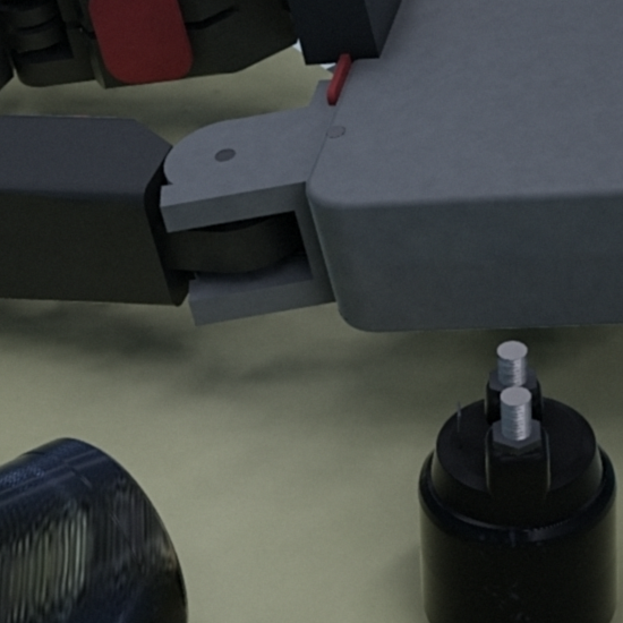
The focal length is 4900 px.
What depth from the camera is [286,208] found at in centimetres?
133.0

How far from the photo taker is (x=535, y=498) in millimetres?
1254

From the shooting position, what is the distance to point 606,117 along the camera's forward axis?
131.3 cm

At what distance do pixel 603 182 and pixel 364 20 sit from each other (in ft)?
0.335

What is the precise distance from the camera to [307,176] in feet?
4.352

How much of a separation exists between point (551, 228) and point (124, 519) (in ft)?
0.473

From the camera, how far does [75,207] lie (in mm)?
1350

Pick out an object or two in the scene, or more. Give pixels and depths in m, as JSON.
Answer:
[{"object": "black solenoid", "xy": [538, 600], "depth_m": 1.270}]

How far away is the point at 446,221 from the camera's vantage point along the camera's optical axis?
1304 millimetres

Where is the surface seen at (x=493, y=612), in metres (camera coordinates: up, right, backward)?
(-0.078, 0.047, -1.273)

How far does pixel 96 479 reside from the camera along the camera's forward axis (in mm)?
1248

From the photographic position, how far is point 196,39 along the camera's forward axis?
1.444 meters

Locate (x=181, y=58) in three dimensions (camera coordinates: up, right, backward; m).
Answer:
(0.075, -0.038, -1.446)

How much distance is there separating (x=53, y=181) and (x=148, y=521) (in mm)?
143

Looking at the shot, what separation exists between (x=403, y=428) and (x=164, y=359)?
7.6 centimetres
